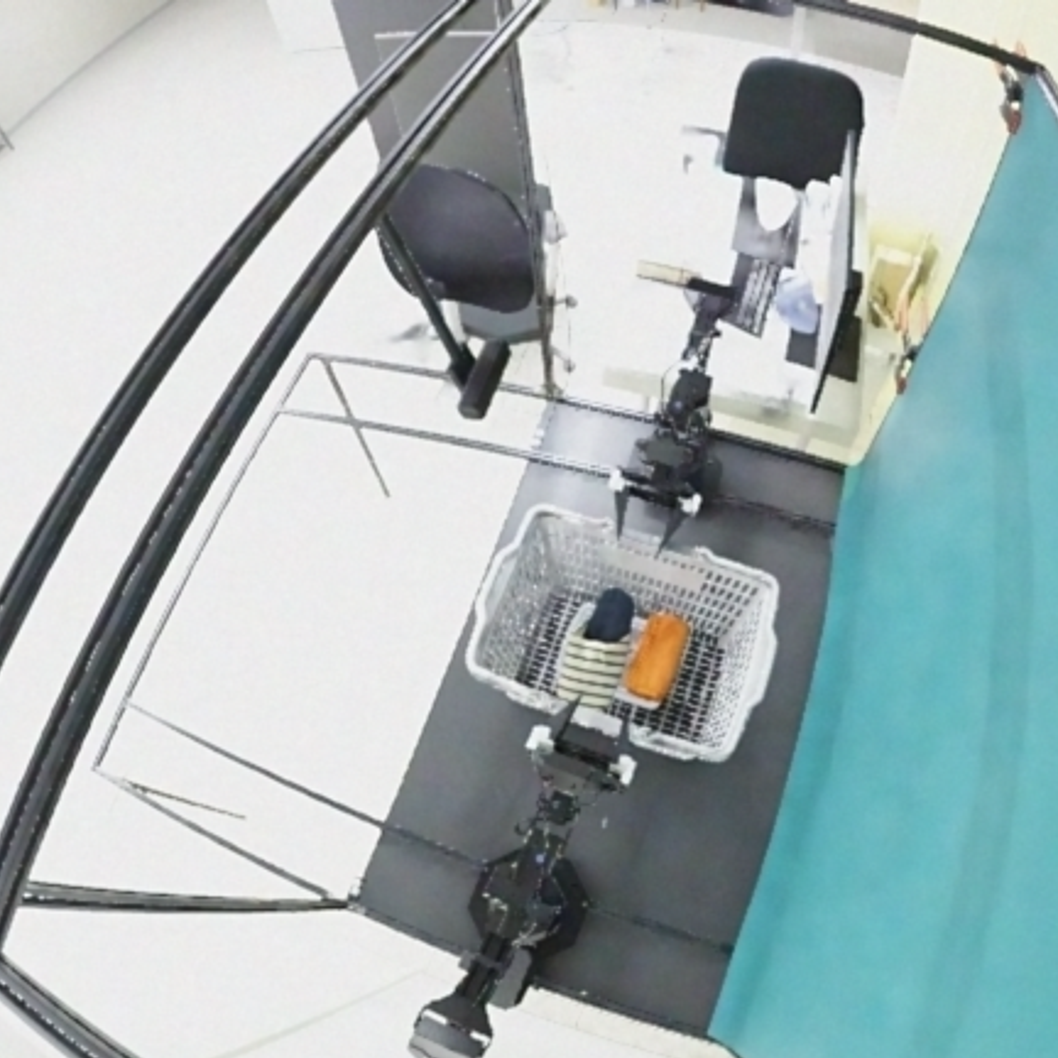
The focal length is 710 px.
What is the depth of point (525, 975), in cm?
112.0
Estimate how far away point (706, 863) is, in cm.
116.8
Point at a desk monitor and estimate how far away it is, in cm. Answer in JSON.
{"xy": [846, 292], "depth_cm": 111.2}
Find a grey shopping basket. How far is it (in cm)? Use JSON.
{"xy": [753, 686], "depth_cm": 104.3}
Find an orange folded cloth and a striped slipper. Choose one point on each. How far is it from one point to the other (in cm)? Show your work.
Orange folded cloth: pixel (650, 672), depth ~ 121.6 cm
Striped slipper: pixel (606, 635), depth ~ 127.8 cm
Difference in the image plane ~ 9.1 cm
Depth difference = 127.8 - 121.6 = 6.2 cm
Total distance = sqrt(difference in the image plane**2 + depth difference**2) = sqrt(9.1**2 + 6.2**2) = 11.0 cm
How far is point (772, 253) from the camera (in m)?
1.748
